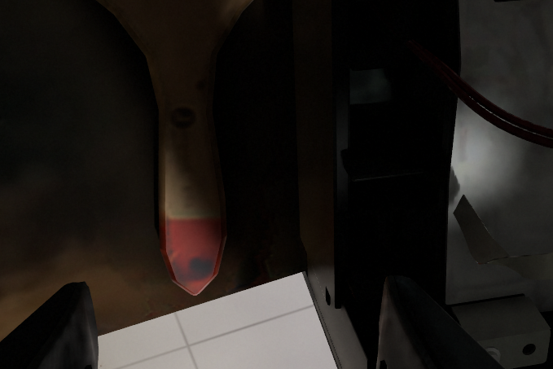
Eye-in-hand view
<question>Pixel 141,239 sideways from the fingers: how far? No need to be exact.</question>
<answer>0.04 m to the left</answer>
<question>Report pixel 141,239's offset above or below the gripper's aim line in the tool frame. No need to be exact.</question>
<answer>0.08 m down</answer>
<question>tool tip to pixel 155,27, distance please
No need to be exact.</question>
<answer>Roughly 0.12 m</answer>
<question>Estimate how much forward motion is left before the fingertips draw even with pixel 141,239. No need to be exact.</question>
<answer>Roughly 0.11 m</answer>
